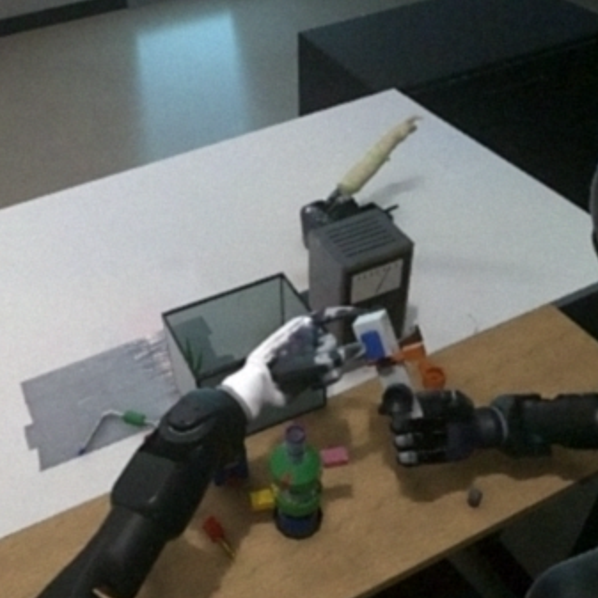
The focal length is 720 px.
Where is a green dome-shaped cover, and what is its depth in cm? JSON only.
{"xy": [302, 476], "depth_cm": 84.2}
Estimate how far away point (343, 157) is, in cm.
159.3
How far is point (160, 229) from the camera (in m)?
1.446
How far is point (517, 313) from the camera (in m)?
1.195
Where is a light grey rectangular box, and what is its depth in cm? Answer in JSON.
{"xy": [380, 330], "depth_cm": 76.9}
